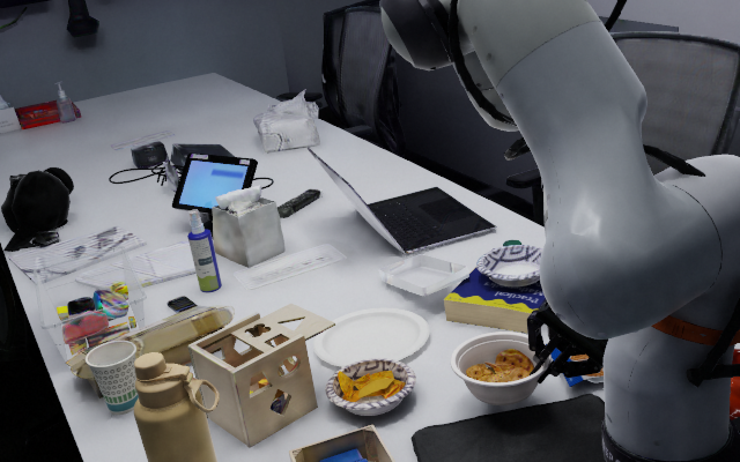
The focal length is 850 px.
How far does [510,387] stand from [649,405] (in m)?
0.529

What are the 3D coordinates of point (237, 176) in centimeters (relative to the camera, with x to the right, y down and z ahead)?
(-34.0, -14.1, 217.9)

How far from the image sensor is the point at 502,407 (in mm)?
1361

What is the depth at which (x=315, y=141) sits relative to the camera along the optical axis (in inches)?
113.20

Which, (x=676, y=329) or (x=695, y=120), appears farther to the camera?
(x=695, y=120)

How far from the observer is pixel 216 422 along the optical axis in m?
1.419

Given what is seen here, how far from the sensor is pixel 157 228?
235.0cm

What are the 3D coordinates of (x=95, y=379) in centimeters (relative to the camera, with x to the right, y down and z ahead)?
(-49.9, 27.0, 153.9)

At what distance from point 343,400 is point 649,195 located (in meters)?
0.804

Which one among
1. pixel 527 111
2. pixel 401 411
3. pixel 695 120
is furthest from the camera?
pixel 695 120

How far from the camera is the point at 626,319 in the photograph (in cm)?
65.6

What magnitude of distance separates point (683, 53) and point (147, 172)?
174.3cm

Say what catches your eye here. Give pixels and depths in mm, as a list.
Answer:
- wooden shape sorter cube (251, 409): 1335 mm
- clear plastic tray (424, 282): 1742 mm
- spray bottle (204, 252): 1872 mm
- laptop (389, 218): 2148 mm

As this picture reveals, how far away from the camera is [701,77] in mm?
2435

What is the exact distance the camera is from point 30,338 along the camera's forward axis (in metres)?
2.495

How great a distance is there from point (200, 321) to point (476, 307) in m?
0.526

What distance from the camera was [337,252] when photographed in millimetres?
2024

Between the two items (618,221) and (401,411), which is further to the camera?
(401,411)
